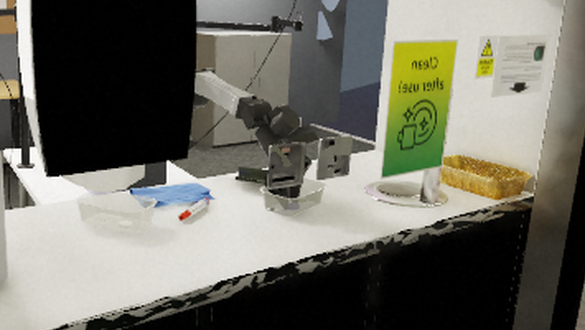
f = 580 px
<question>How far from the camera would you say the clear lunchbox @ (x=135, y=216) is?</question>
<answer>4.1 ft</answer>
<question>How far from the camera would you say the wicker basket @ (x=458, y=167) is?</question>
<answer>6.1 ft</answer>
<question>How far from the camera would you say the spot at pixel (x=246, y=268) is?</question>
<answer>3.8 ft</answer>
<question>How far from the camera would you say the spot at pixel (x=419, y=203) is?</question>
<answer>5.2 ft</answer>
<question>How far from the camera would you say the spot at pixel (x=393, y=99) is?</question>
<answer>4.1 ft</answer>
